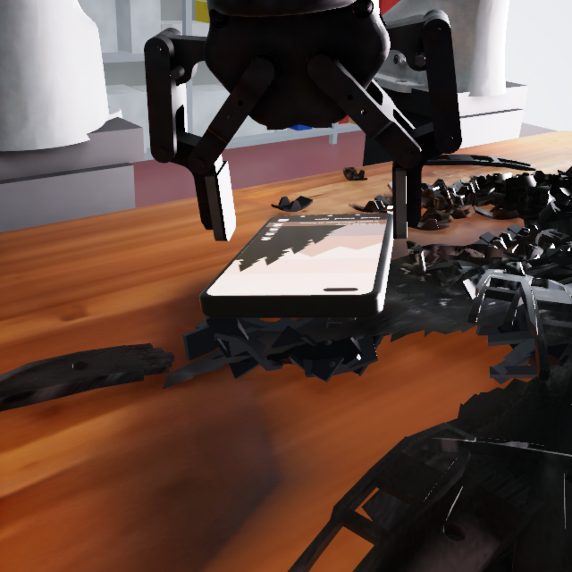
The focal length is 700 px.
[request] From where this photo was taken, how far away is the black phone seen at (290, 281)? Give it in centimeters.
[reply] Approx. 31.3 centimetres.
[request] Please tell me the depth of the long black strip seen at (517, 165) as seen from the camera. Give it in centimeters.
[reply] Approx. 61.4 centimetres.
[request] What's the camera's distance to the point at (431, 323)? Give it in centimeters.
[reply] Approx. 32.6 centimetres.
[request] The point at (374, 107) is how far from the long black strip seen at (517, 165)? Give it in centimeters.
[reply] Approx. 34.8 centimetres.
